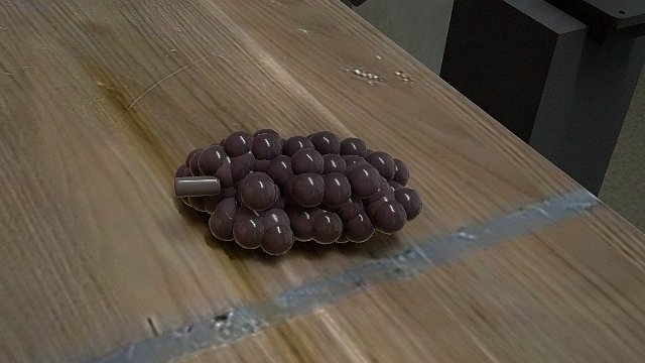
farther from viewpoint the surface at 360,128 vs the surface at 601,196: the surface at 601,196
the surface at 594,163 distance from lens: 922 mm
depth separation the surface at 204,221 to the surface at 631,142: 1741 mm
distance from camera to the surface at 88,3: 727 mm
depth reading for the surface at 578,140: 880 mm
